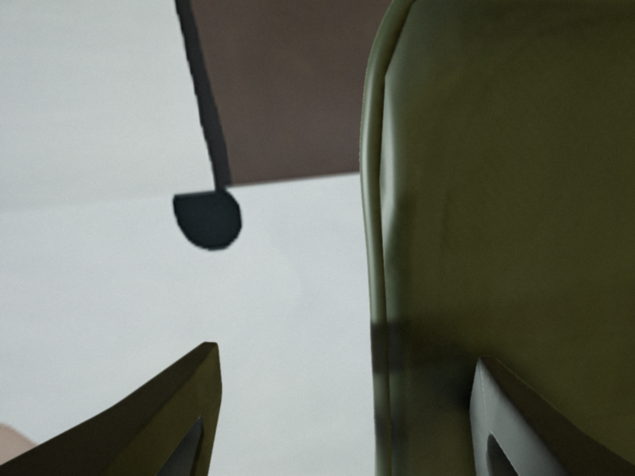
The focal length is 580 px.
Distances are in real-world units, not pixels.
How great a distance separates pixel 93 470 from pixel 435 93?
0.255 ft

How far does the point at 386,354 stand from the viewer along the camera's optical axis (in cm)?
11.2

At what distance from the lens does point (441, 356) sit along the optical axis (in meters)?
0.11

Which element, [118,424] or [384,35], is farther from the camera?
[384,35]

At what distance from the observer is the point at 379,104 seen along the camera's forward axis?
0.10m

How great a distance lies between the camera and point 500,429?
95mm

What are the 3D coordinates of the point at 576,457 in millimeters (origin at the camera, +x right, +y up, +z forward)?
(32, -27, 73)

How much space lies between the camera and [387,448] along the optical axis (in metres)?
0.12

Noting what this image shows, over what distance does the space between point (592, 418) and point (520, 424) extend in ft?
0.17

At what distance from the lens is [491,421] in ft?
0.33

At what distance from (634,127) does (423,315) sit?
0.175 feet

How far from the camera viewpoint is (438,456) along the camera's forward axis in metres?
0.12

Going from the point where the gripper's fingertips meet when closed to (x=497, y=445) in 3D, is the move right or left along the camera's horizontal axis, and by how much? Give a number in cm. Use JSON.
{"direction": "right", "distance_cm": 2.6}

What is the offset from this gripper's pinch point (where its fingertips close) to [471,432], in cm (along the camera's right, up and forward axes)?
(2.6, -1.3, 0.3)

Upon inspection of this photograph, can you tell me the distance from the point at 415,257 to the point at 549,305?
0.03 metres

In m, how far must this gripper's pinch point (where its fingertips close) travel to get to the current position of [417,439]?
0.02

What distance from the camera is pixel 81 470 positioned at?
66 millimetres

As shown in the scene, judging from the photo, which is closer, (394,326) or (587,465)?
(587,465)

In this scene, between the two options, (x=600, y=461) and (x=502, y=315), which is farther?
(x=502, y=315)

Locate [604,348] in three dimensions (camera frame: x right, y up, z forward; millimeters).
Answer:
(60, -23, 121)

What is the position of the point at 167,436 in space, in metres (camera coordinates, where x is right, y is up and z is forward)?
(-0.022, -0.029, 0.087)

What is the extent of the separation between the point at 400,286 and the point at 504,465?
0.118ft

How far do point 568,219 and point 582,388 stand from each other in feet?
0.12

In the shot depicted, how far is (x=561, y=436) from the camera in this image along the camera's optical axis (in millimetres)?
78
